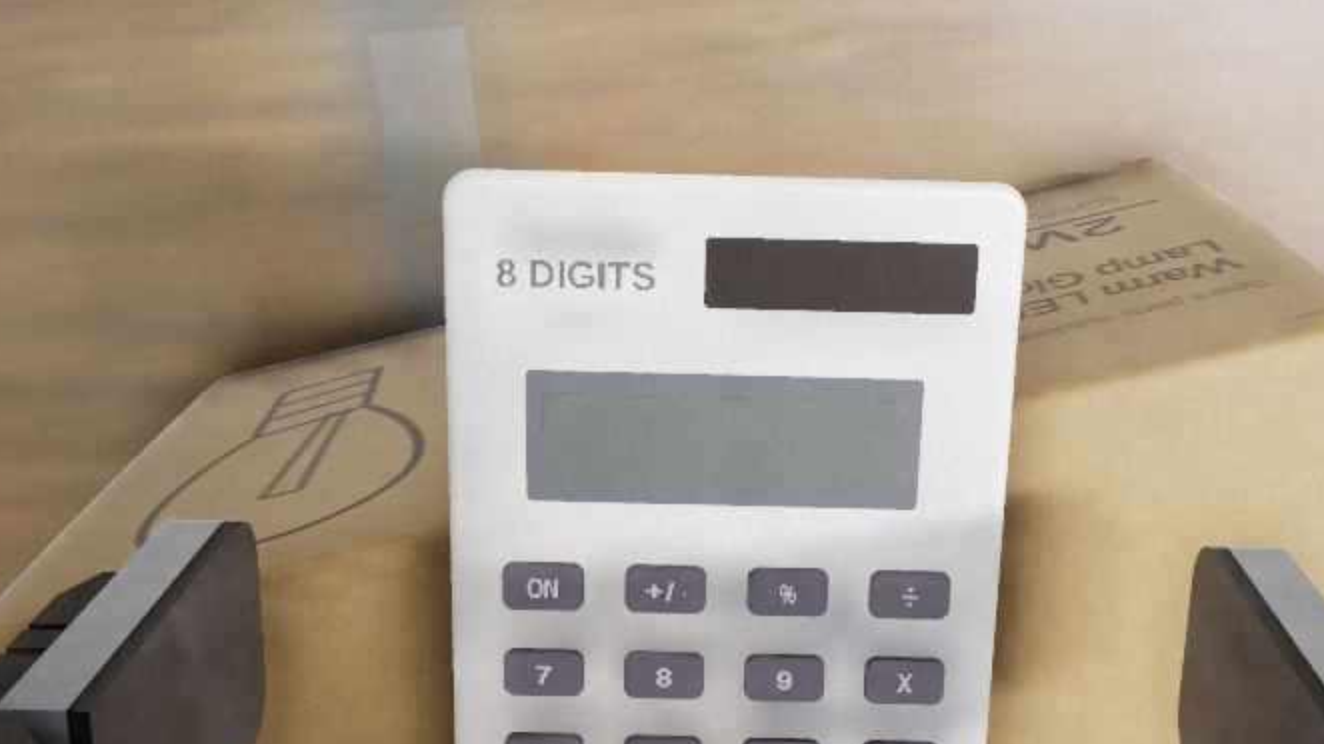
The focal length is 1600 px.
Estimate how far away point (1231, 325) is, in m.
0.167
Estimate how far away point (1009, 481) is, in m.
0.163
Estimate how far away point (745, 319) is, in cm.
15.2
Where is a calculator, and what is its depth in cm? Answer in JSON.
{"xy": [807, 523], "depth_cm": 15.7}
